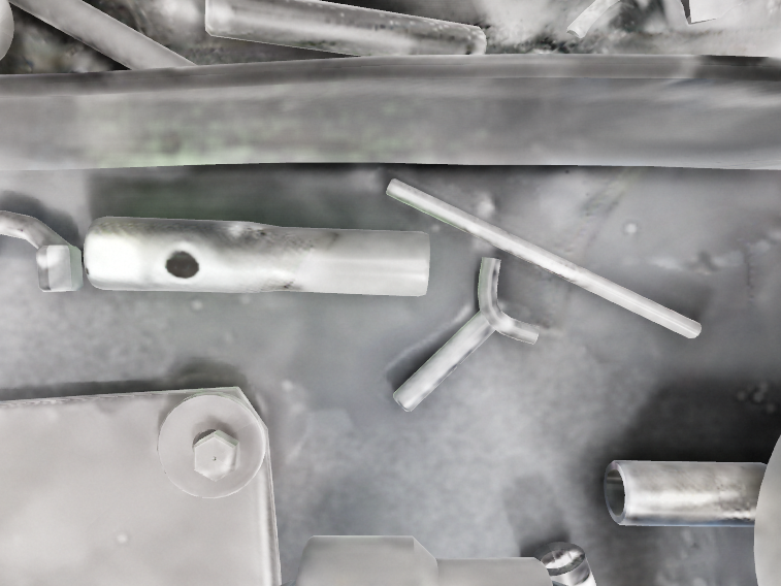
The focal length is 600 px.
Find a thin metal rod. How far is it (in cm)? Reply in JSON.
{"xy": [606, 288], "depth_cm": 18.4}
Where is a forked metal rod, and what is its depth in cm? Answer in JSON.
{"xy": [455, 357], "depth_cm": 18.6}
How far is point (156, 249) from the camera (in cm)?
16.9
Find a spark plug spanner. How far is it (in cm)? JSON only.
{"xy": [213, 267], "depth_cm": 17.0}
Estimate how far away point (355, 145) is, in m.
0.139
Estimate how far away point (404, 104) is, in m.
0.104
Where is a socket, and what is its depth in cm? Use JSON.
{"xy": [635, 505], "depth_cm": 17.6}
